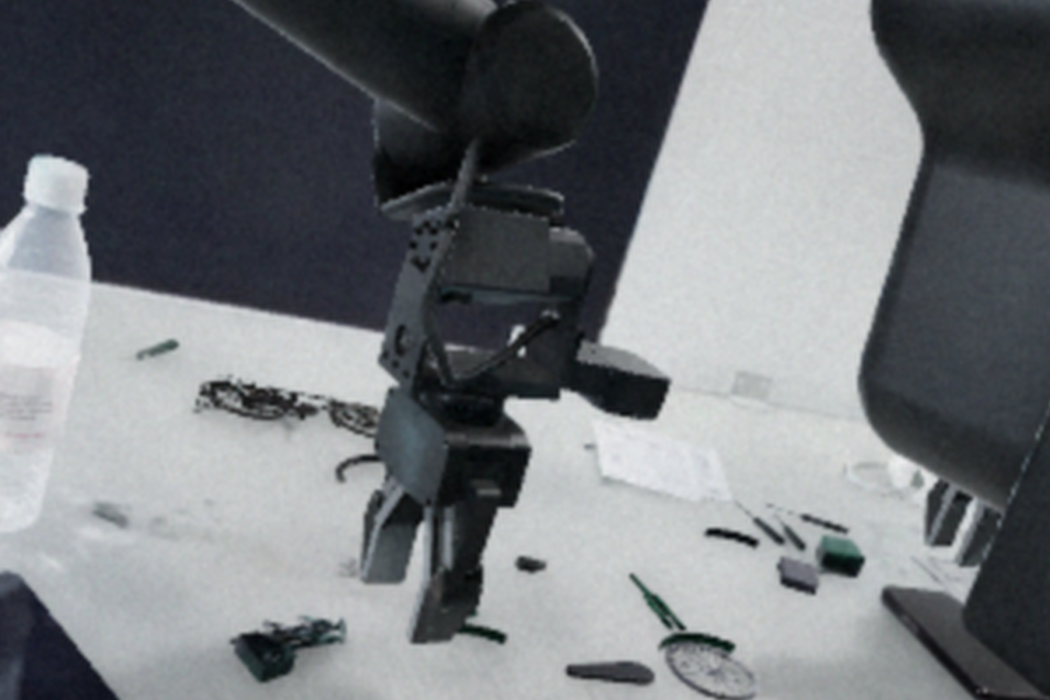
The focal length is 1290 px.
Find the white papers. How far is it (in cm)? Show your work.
Position in the image: (701, 474)
Endpoints: (599, 444), (723, 480)
Span in the image = √((723 - 599)² + (480 - 444)²) = 129 px
True span ≈ 12.9 cm
Depth = focal length × true span / span in the image = 1290 × 12.9 / 129 = 129.0 cm
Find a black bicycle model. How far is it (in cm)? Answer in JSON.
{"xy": [281, 404], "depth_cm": 107.2}
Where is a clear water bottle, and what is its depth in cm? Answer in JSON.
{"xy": [40, 323], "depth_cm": 73.4}
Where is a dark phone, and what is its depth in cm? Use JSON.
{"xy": [8, 694], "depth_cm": 63.5}
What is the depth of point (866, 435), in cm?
155.4
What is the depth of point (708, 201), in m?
1.44
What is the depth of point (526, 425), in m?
1.25
